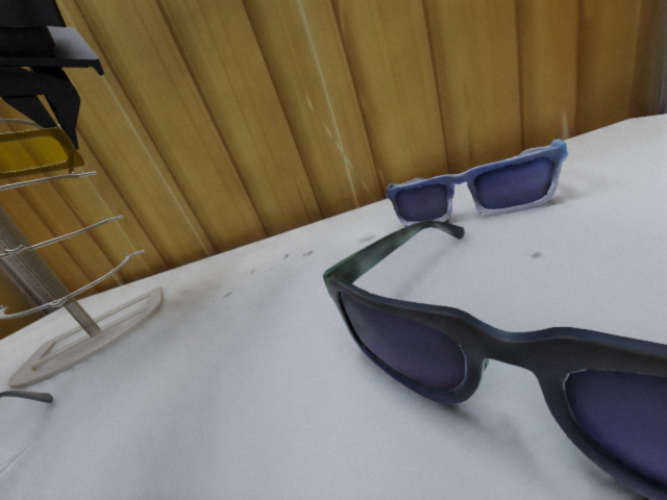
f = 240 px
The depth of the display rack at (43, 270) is 244 millimetres.
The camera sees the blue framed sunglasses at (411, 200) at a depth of 245 millimetres.
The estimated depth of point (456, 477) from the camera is 66 millimetres.
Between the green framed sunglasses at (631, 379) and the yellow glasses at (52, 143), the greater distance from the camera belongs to the yellow glasses.
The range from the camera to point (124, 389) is 159 millimetres.
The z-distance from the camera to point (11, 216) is 484 millimetres.
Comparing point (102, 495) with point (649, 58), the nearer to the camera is point (102, 495).
